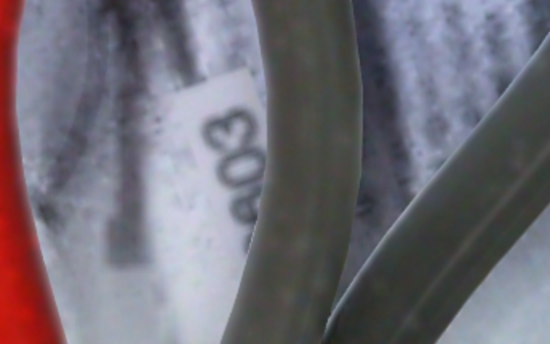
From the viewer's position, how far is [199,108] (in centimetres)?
12.4

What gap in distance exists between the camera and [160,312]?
129 mm

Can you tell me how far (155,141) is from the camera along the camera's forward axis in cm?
12.4

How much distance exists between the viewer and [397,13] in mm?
123

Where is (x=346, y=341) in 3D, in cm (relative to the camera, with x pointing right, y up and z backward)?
(0.6, -1.3, -10.0)

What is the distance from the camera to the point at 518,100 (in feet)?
0.324

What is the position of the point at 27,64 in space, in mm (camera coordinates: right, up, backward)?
(-24, 10, -122)

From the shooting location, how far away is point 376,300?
0.099m

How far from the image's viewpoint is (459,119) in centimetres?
12.7

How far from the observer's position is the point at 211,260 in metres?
0.128

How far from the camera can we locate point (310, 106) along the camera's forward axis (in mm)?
92

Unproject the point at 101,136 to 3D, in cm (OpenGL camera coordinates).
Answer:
(-1.7, 0.3, -12.3)
